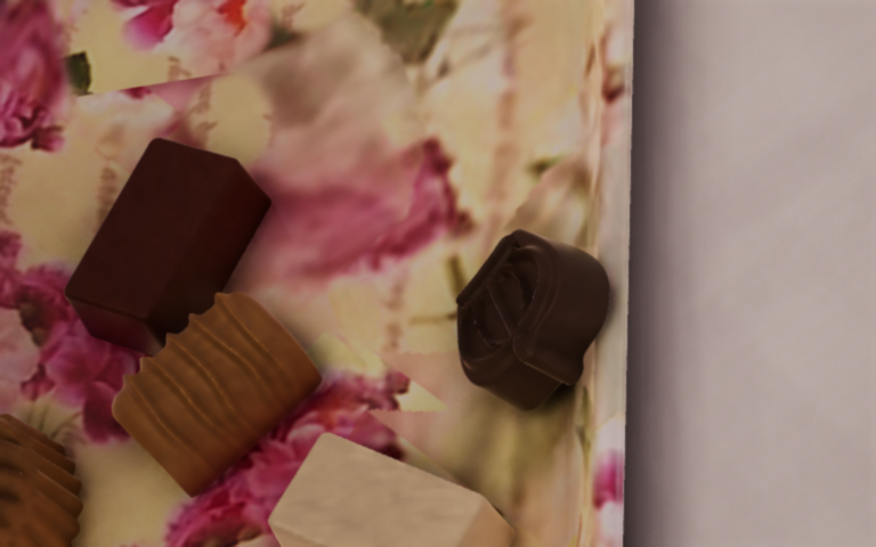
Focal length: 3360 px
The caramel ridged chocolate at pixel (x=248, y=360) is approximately 3.1 cm in width.
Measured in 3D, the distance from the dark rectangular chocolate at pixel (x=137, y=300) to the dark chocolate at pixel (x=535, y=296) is 7.7 cm.
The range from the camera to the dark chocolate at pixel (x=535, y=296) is 54.4 cm.
